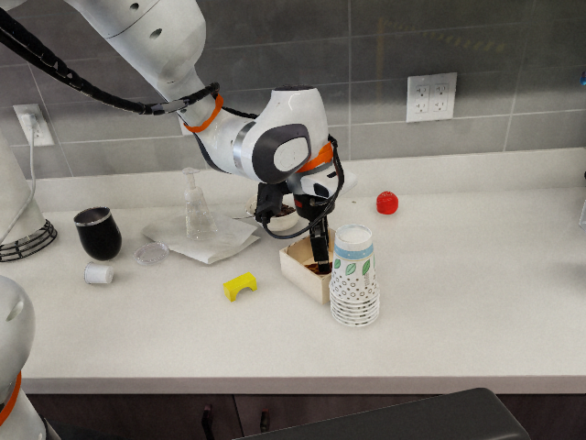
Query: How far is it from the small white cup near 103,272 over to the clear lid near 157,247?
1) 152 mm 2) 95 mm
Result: 1
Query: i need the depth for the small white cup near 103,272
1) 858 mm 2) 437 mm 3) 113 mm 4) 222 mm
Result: 1
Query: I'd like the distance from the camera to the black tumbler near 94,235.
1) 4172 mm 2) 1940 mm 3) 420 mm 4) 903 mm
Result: 4
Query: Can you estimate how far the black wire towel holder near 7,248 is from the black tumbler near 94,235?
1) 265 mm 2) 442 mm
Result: 1
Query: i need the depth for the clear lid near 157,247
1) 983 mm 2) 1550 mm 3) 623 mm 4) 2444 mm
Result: 1
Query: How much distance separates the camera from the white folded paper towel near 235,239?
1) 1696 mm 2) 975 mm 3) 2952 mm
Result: 2
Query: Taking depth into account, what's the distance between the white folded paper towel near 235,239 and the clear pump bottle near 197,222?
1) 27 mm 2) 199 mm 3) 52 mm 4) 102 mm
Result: 4
